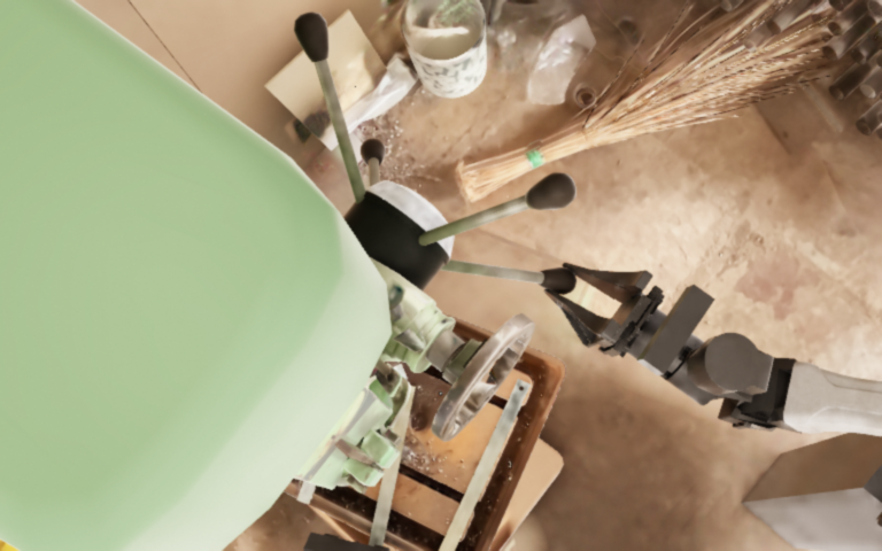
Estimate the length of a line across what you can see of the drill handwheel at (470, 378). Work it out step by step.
True size ≈ 12.9 cm
Edge pixels: (431, 431), (520, 313)
Apparent size = √((520 - 431)² + (431 - 313)²) = 148 px
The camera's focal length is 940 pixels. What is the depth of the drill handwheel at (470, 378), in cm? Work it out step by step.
Depth = focal length · true size / apparent size = 940 · 12.9 / 148 = 81.9 cm
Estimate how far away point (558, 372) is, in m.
1.331
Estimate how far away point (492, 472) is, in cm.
130.4
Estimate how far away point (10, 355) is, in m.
0.461
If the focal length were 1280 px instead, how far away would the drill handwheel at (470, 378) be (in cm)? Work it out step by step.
Depth = focal length · true size / apparent size = 1280 · 12.9 / 148 = 111.6 cm
